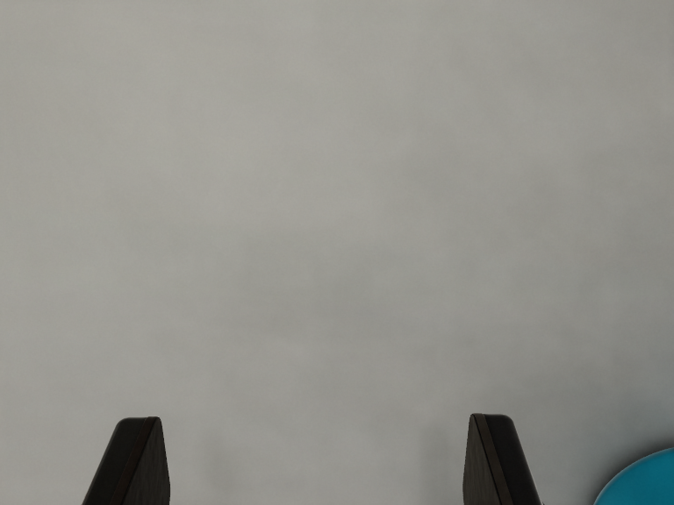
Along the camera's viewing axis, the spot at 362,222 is 0.168 meters out.
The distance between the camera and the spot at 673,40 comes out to 0.147 meters.
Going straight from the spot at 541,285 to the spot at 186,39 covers 0.109 meters.
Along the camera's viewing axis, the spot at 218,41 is 0.151 meters out.
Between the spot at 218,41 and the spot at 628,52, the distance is 0.094 meters.
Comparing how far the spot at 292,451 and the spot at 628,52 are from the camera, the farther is the spot at 292,451.
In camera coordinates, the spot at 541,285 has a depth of 0.173 meters.
